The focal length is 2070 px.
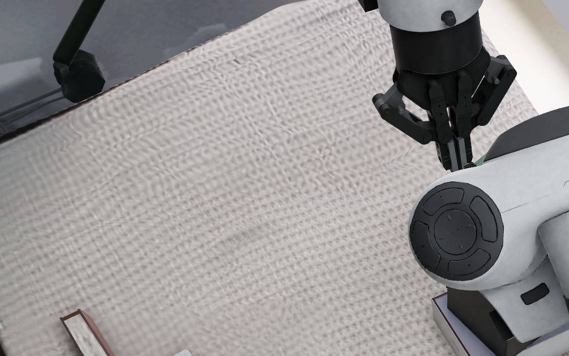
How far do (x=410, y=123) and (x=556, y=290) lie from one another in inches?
10.62

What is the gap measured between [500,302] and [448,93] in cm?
26.1

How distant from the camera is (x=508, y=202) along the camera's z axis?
1414mm

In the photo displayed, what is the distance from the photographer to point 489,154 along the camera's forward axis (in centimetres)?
146.6

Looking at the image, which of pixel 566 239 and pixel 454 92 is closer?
pixel 566 239

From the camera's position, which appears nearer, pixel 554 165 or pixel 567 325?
pixel 554 165

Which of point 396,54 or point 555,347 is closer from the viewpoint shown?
point 396,54

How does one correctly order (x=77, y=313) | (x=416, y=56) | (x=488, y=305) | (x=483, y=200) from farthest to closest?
(x=77, y=313), (x=488, y=305), (x=416, y=56), (x=483, y=200)

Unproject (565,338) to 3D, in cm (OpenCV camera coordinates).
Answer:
(26.3, 15.0, 193.2)

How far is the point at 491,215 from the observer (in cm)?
140.9

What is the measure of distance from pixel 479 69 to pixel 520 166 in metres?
0.334

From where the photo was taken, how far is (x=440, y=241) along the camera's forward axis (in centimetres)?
142.6

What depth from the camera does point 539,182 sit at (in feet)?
4.663

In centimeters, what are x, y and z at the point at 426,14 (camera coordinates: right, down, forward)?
(11.5, -13.2, 166.9)

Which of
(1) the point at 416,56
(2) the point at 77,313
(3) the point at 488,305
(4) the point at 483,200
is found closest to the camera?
(4) the point at 483,200

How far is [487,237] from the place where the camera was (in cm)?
141.0

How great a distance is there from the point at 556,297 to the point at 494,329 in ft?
1.102

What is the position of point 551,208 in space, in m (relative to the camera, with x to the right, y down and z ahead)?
(0.183, 0.021, 1.421)

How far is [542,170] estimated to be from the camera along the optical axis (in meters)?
1.424

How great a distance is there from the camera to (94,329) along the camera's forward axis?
2.000 metres

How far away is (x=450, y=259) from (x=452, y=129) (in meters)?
0.389

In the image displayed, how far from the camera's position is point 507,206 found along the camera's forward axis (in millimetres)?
1413

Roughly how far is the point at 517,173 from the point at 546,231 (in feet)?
0.177
